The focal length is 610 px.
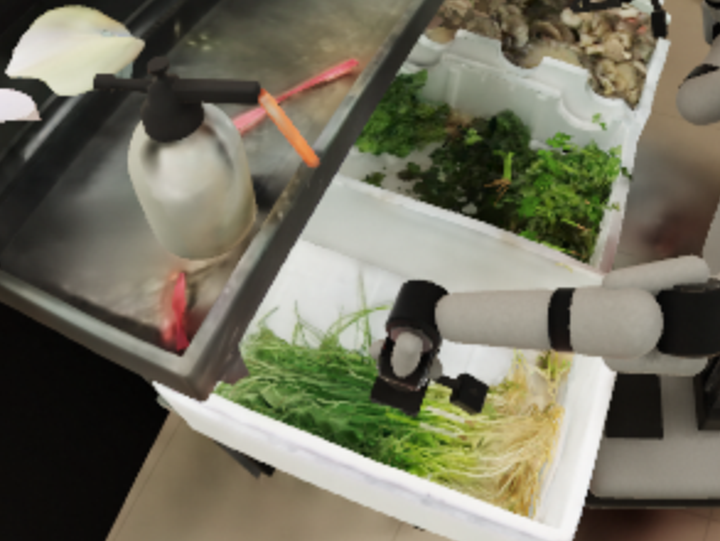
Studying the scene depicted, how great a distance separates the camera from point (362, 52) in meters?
0.921

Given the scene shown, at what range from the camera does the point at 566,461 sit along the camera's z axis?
0.778 metres

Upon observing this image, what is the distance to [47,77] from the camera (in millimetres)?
639

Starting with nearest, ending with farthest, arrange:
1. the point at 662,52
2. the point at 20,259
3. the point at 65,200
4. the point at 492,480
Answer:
the point at 20,259
the point at 65,200
the point at 492,480
the point at 662,52

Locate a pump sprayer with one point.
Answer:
(183, 183)

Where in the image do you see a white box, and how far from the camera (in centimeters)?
(561,77), 112.5 centimeters

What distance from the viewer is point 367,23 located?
966 mm

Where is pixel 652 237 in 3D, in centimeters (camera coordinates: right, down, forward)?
(100.0, -12.5, 192.7)

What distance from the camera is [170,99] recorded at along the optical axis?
554mm

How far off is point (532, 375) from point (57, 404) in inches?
47.62

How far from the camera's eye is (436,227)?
3.005 ft

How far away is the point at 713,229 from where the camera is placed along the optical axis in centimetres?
93.9

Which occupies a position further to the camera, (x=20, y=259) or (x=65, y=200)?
(x=65, y=200)

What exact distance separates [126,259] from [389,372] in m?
0.350

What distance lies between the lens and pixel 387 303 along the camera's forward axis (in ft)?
3.426

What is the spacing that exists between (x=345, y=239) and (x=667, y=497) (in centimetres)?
100.8

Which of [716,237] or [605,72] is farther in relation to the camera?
[605,72]

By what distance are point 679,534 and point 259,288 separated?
1336 millimetres

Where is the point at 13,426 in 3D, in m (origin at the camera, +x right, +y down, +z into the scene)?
(-0.876, 0.371, 1.327)
